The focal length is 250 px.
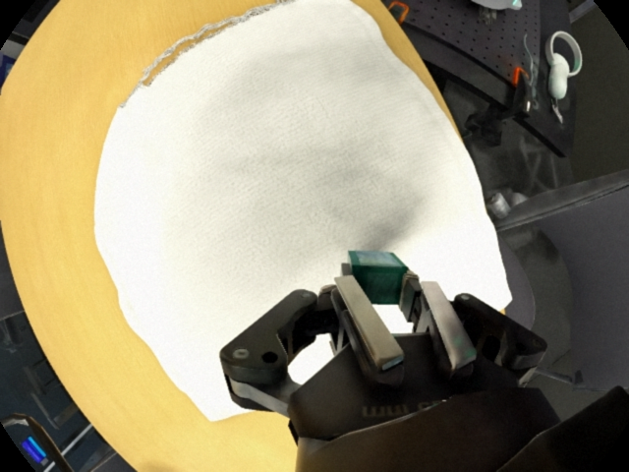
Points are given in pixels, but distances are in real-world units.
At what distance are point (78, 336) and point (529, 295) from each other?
37.92 inches

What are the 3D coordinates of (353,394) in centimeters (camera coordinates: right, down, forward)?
(1.2, 4.7, 6.4)

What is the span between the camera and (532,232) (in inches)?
45.46

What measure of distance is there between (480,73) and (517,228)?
131.2 cm

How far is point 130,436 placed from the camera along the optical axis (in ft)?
1.03

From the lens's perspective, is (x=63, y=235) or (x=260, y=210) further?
(x=63, y=235)

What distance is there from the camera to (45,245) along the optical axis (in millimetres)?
258

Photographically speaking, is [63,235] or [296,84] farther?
[63,235]

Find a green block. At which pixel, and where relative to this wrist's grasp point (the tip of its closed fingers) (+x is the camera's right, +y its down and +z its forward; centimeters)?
(371, 269), offset (-0.7, -0.9, -2.1)

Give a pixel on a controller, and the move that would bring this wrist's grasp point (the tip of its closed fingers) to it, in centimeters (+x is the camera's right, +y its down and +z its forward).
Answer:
(555, 85), offset (38.9, -29.8, 7.0)

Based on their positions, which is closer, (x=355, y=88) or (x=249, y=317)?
(x=355, y=88)

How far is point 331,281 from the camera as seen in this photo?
229 mm

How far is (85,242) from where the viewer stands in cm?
24.8

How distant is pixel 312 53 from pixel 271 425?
17.22 inches

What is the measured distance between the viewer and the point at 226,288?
237 mm

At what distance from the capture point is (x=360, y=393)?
64 mm

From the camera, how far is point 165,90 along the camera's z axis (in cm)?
21.0

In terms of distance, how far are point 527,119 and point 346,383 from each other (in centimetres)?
47.3

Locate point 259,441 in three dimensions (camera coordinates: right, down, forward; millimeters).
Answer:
(-79, 298, 275)
